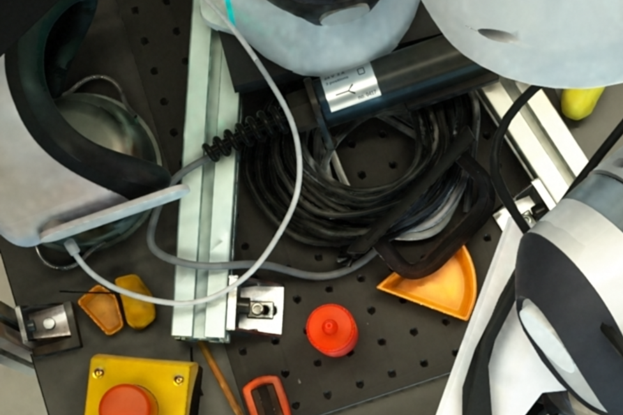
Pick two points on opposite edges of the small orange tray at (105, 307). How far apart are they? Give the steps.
True size ~ 2.4 cm
Endpoints: (93, 320), (116, 298)
Size in pixels = sqrt((116 - 93)**2 + (320 - 298)**2) = 32 px
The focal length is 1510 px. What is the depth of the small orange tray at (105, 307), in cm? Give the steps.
Distance from the camera = focal length * true size / size in pixels = 1510 * 2.4 / 32 = 113.2 cm
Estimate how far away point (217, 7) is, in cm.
110.7
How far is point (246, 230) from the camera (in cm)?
115.0
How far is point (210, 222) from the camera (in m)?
1.122
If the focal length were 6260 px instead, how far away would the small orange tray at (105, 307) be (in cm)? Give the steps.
Distance from the camera = focal length * true size / size in pixels = 6260 * 2.4 / 32 = 469.5 cm
